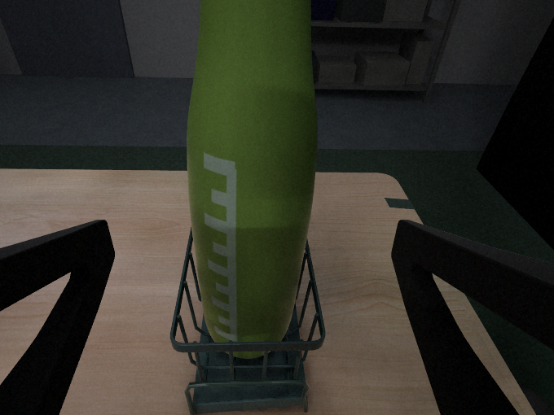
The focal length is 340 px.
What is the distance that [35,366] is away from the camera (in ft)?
0.261

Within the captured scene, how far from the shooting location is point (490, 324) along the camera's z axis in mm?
1146

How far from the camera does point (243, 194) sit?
0.154m

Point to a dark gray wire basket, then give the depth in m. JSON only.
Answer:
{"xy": [287, 381], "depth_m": 0.227}

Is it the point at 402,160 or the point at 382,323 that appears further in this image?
the point at 402,160

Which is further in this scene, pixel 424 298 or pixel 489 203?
pixel 489 203

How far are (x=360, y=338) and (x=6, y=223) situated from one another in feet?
1.403

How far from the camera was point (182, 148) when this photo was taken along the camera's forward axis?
192.1cm

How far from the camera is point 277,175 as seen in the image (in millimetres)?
152

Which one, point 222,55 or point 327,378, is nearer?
point 222,55

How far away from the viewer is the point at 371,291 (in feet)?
1.185

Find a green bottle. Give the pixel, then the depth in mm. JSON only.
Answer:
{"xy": [226, 147], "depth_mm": 143}

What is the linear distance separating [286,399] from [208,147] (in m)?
0.197

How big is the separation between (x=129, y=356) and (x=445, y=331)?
28.0 cm

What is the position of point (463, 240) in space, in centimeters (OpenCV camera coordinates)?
(4.2, 0.7, 8.1)

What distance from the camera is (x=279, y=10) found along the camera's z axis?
0.120m

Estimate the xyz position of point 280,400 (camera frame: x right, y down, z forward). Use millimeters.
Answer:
(2, 138, 251)

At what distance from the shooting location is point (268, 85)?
0.132m

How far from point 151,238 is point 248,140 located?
30.2cm
